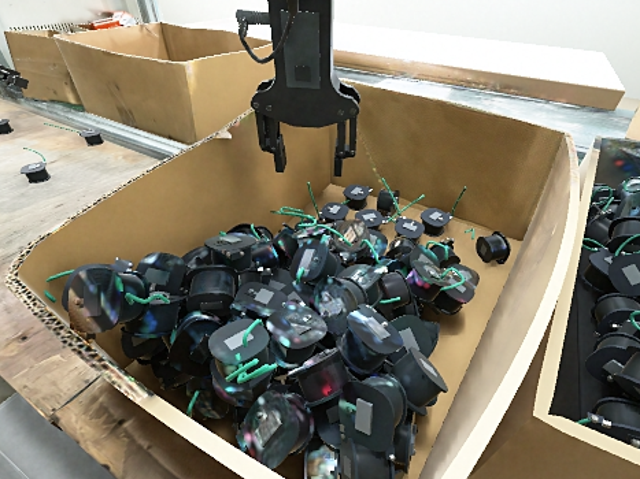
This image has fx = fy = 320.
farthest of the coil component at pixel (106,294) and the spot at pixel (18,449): the spot at pixel (18,449)
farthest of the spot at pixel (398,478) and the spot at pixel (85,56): the spot at pixel (85,56)
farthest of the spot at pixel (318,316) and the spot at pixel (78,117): the spot at pixel (78,117)
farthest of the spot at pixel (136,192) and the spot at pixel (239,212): the spot at pixel (239,212)
